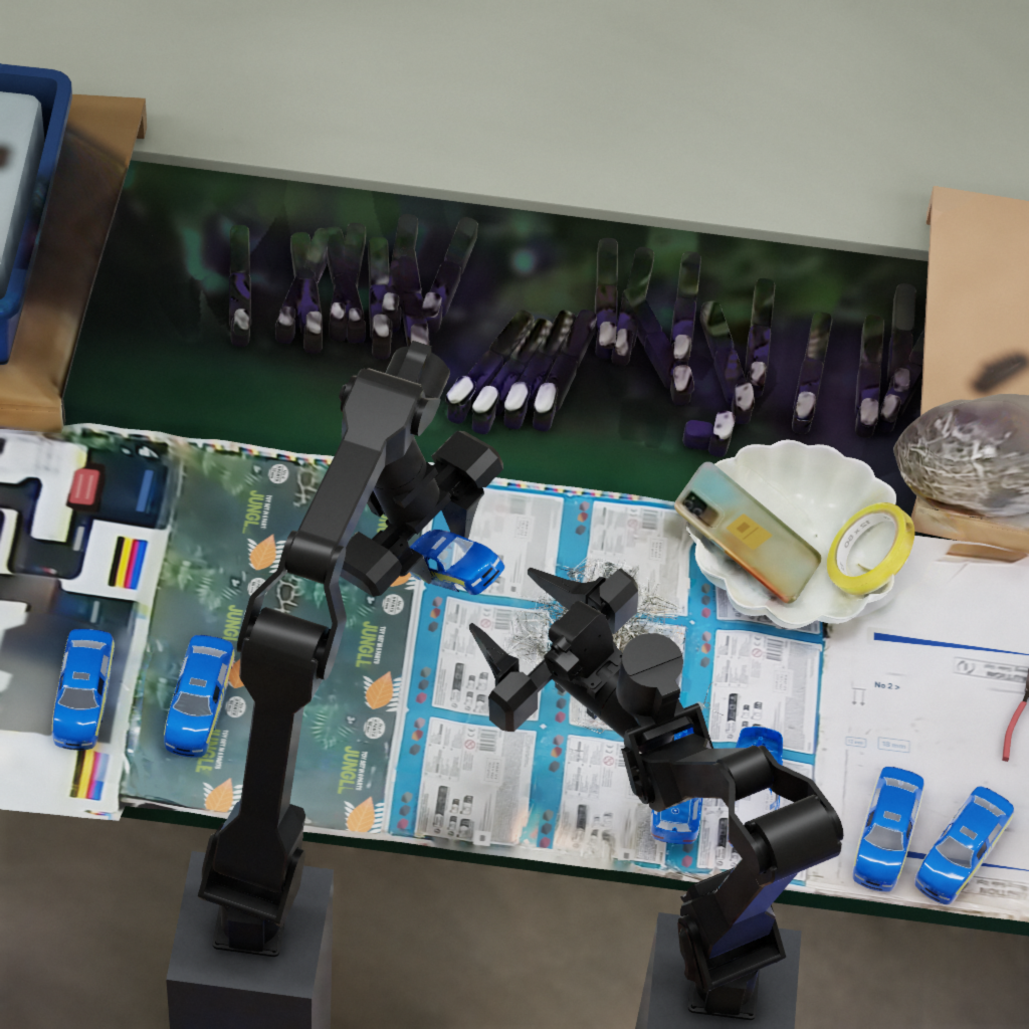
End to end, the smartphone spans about 0.16 meters.
